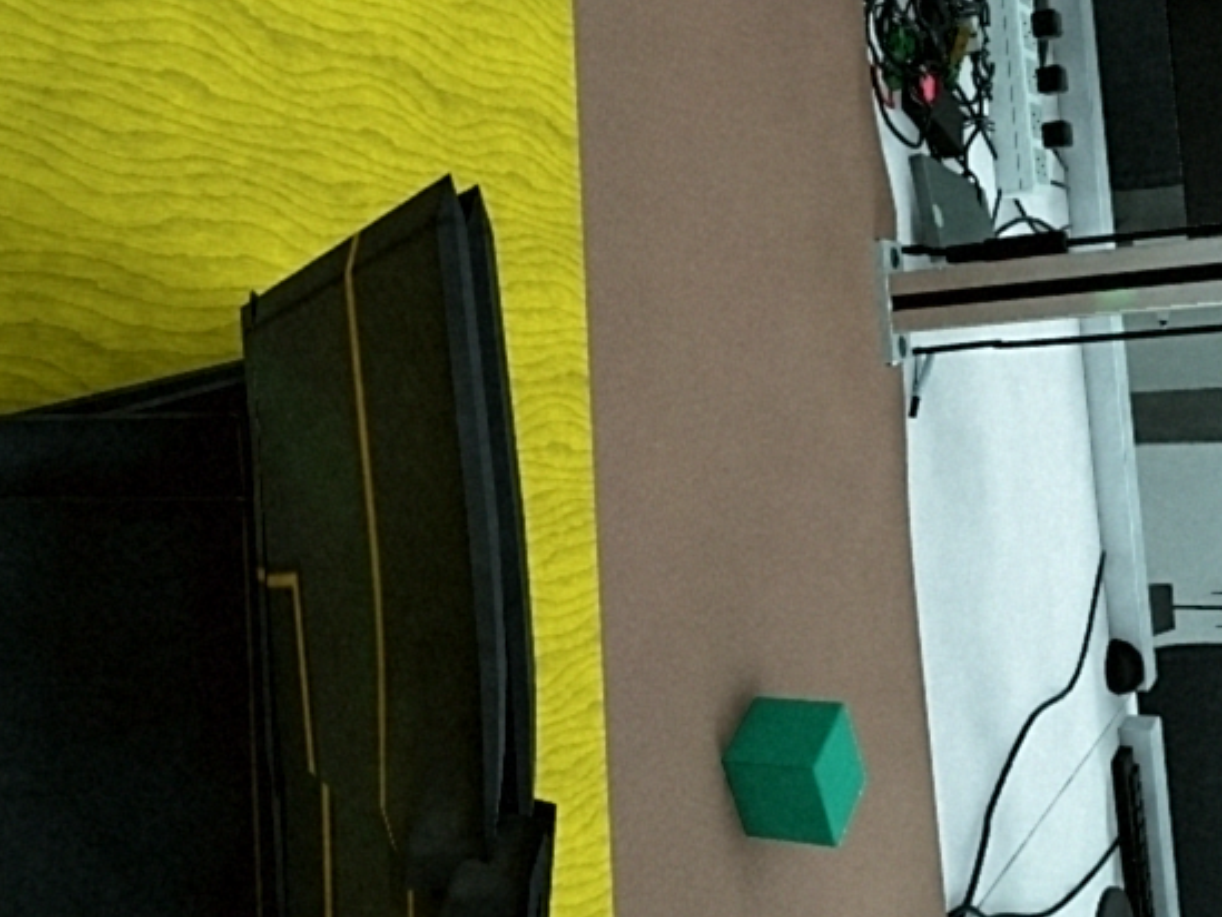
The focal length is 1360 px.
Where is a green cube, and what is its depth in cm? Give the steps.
Location: (800, 746)
Opposite edges: (788, 840), (798, 699)
Size in pixels = √((798 - 788)² + (840 - 699)²) = 141 px
True size ≈ 6.8 cm
Distance = focal length × true size / size in pixels = 1360 × 6.8 / 141 = 65.6 cm
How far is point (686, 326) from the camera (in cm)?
68.0
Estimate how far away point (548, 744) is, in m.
0.398
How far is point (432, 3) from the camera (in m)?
0.379
